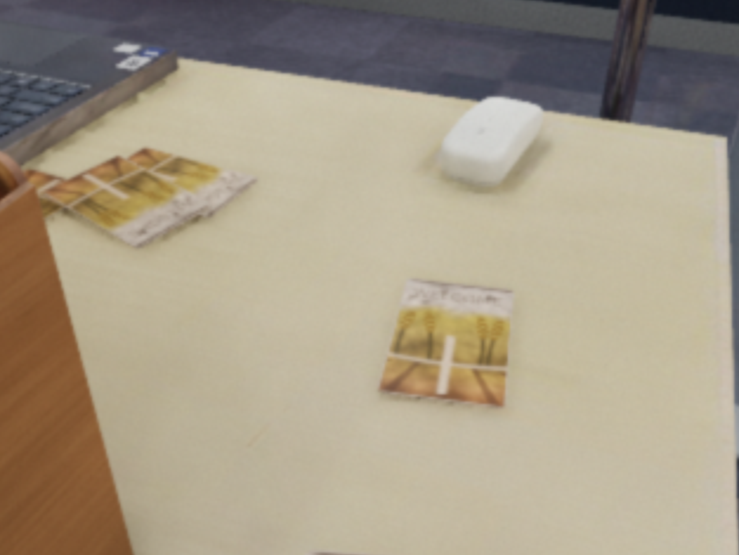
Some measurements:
pixel (499, 331) depth estimate = 36.6 centimeters
the welcome card located at (466, 367) distance from viewpoint = 34.5 centimeters
viewer distance to the white mouse located at (494, 149) = 47.3 centimeters
pixel (72, 518) z distance from camera = 22.9 centimeters
depth separation pixel (522, 362) to pixel (641, 260) = 6.9 centimeters
pixel (711, 272) z-depth = 41.2 centimeters
pixel (48, 272) distance from viewpoint = 19.7 centimeters
